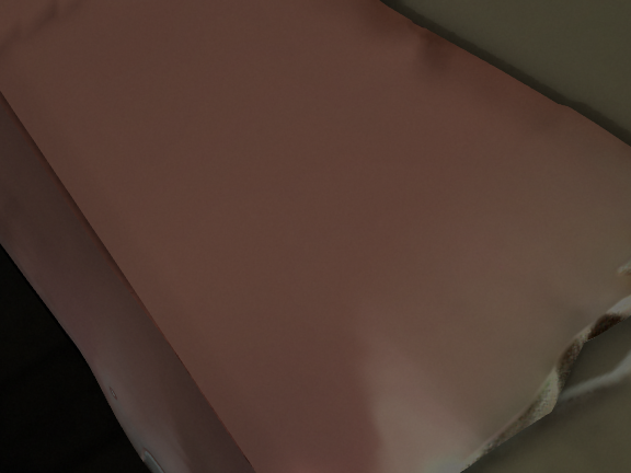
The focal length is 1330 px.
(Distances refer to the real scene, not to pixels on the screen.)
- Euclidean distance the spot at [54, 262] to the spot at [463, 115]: 106 millimeters
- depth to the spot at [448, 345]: 304 millimeters
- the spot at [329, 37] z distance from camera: 319 millimeters
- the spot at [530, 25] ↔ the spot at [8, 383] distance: 1304 millimeters
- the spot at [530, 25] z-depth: 339 millimeters
